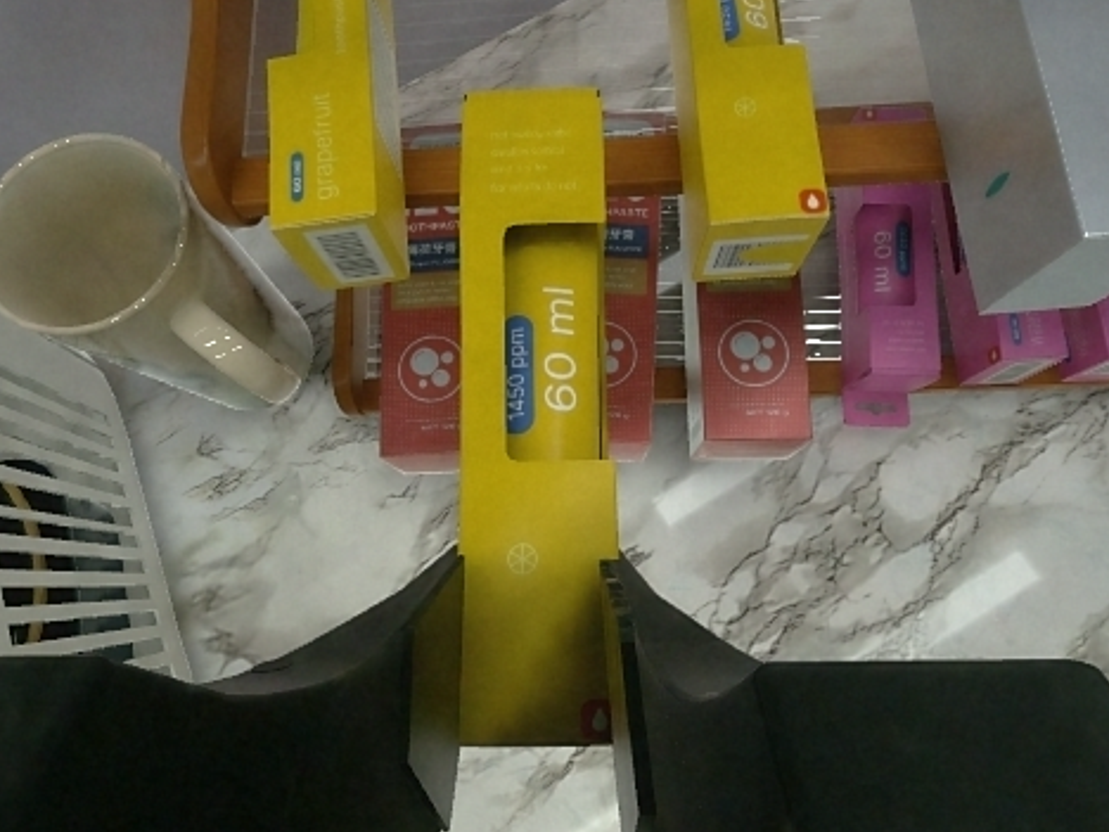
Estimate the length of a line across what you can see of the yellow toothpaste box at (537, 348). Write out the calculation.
Physical size ≈ 16.0 cm
Edge pixels: (537, 87), (537, 746)
Size in pixels = 746 - 87 = 659 px
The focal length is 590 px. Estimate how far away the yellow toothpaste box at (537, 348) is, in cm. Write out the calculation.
Distance = focal length * physical size / size in pixels = 590 * 16.0 / 659 = 14.3 cm
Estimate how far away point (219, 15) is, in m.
0.22
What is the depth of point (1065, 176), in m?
0.17
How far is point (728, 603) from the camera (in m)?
0.35
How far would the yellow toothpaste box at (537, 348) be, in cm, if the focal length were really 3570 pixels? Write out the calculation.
Distance = focal length * physical size / size in pixels = 3570 * 16.0 / 659 = 86.7 cm
